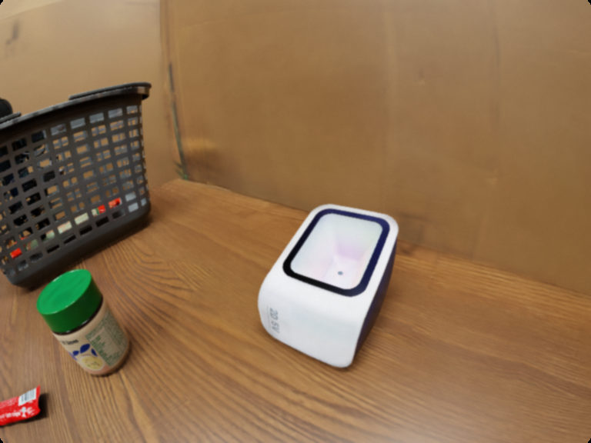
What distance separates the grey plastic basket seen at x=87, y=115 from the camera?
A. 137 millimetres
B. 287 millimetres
B

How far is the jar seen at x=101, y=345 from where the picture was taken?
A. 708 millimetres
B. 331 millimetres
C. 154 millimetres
C

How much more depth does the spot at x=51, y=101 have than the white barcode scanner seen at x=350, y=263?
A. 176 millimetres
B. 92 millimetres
A

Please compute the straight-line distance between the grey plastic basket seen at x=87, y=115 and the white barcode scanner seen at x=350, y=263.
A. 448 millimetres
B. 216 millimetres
A

